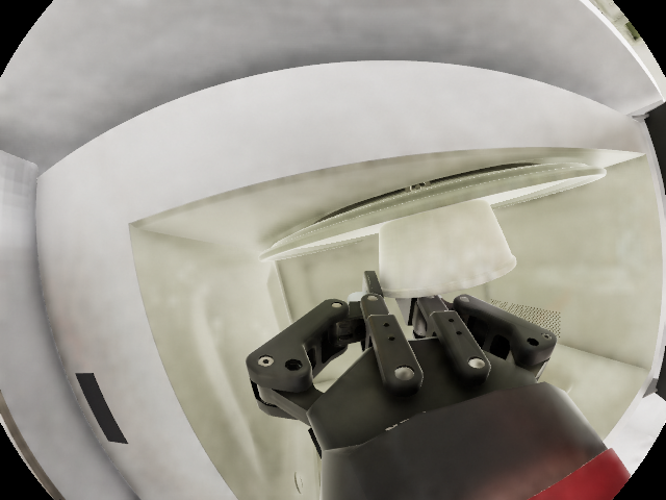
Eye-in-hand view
Question: How far is the surface at [291, 388] located from the surface at [439, 357]?
Answer: ~5.4 cm

Question: What's the camera depth reading for the surface at [315, 370]?
Answer: ~10.5 cm

Question: Find the depth of the surface at [439, 357].
Answer: ~8.4 cm

